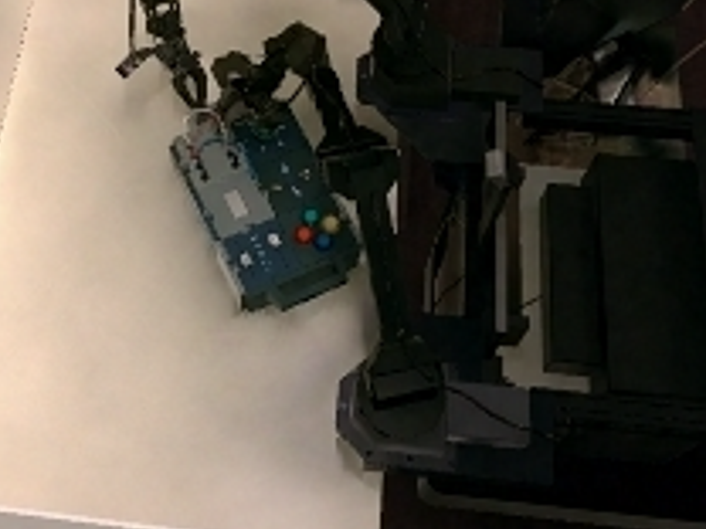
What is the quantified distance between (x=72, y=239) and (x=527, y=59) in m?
0.851

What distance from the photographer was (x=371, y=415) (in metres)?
1.431

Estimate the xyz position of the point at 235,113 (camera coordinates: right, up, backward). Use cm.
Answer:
(-19.0, 24.6, -162.7)

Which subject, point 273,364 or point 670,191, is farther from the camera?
point 670,191

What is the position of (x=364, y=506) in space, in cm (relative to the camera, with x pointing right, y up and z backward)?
(1.5, -36.7, -158.5)

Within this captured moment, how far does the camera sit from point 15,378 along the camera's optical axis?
63.52 inches

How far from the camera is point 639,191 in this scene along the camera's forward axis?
5.804ft

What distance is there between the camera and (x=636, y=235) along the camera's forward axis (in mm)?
1737

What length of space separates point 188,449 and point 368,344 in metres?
0.335

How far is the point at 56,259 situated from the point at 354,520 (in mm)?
652

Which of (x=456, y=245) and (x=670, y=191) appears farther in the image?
(x=456, y=245)

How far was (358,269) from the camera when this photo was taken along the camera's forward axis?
1.729 m

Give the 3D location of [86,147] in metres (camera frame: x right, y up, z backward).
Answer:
(-0.480, 0.210, -1.779)

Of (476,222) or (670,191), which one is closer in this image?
(476,222)

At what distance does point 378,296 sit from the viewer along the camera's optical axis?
1362mm

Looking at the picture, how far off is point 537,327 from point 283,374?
0.449m

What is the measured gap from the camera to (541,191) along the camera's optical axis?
188.0cm

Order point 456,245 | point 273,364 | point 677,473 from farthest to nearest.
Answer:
1. point 677,473
2. point 456,245
3. point 273,364

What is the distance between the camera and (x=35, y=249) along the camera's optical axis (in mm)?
1699

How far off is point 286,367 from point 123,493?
321mm

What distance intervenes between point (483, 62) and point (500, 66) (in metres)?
0.059

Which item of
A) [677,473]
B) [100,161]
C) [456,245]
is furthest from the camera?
[677,473]

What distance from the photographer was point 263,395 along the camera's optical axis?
64.42 inches
